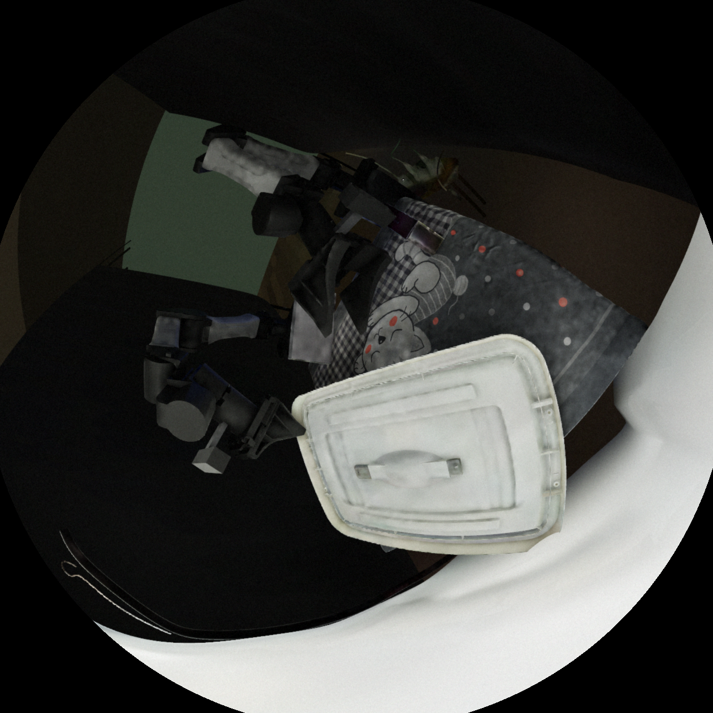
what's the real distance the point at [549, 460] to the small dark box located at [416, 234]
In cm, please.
~34.1 centimetres
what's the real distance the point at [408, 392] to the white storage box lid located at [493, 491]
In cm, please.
~16.3 centimetres
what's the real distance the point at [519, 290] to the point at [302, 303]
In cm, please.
~27.2 centimetres
